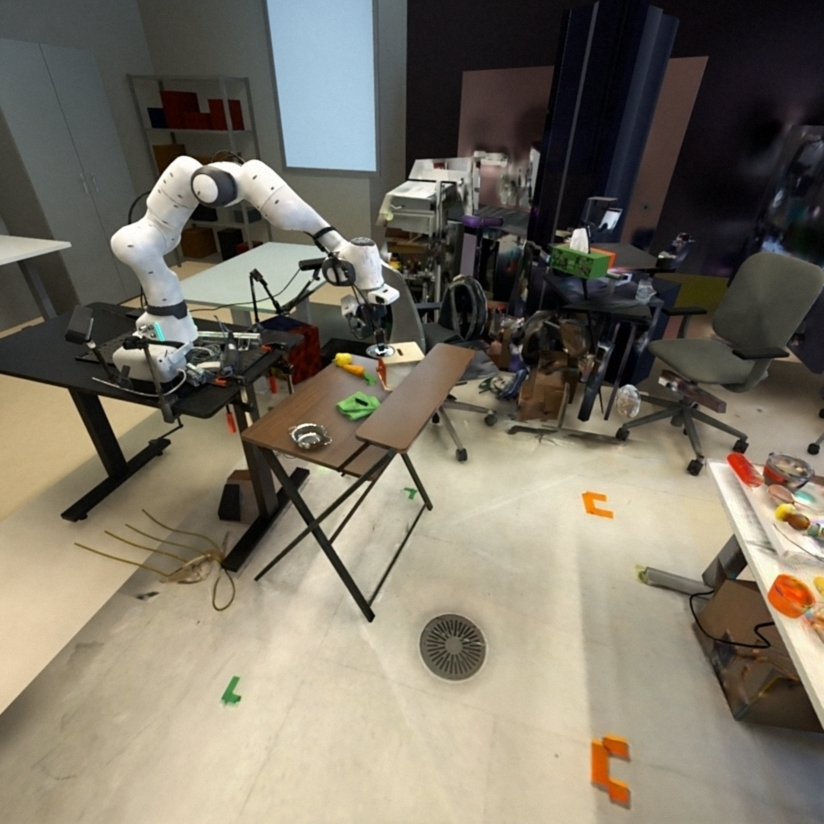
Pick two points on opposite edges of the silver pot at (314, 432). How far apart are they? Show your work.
True size ≈ 9.4 cm
Opposite edges: (294, 440), (326, 433)
Size in the image = √((326 − 294)² + (440 − 433)²) = 33 px
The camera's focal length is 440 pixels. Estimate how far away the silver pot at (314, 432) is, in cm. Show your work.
Depth = focal length × true size / size in the image = 440 × 9.4 / 33 = 125.3 cm
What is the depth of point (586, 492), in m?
2.187
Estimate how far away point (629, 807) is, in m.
1.188
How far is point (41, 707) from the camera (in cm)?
135.8
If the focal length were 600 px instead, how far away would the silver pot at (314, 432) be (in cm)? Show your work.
Depth = focal length × true size / size in the image = 600 × 9.4 / 33 = 170.9 cm
